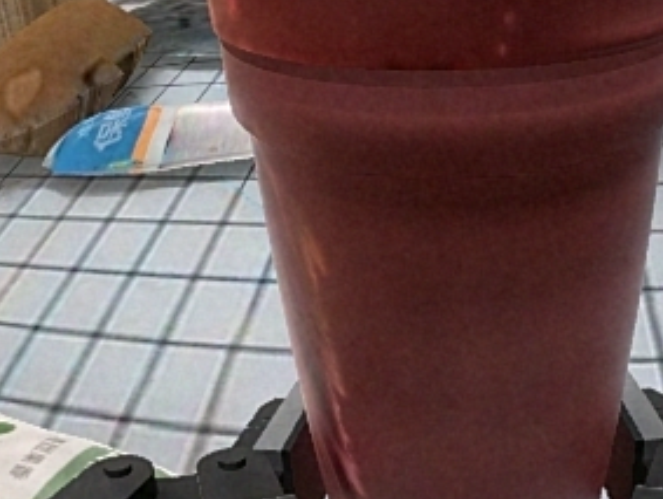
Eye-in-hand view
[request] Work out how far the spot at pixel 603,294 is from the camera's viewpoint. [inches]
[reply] 3.2 in
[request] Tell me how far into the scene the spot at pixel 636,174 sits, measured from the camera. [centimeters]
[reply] 7.5 cm
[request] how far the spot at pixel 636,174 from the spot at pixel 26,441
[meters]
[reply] 0.206 m
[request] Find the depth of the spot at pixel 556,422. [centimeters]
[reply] 9.1 cm
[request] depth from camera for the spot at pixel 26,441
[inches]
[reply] 8.4 in
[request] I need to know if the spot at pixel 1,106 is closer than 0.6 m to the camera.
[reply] yes
